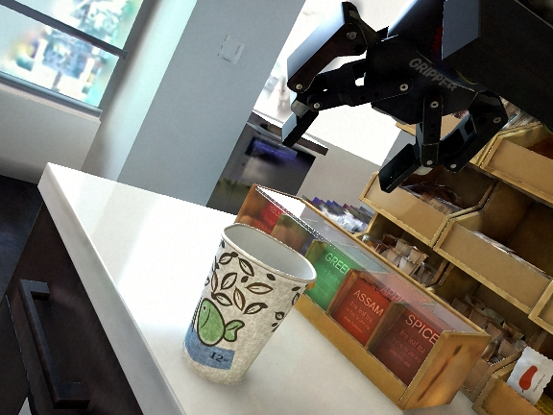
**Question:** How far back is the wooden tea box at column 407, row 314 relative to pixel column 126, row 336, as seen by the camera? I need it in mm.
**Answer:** 99 millimetres.

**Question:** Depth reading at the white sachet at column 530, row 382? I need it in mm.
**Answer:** 631 millimetres.

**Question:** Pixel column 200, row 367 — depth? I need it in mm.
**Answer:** 451 millimetres.

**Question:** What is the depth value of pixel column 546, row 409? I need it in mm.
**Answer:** 669 millimetres.

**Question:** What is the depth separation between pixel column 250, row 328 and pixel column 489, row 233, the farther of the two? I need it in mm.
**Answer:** 388 millimetres.

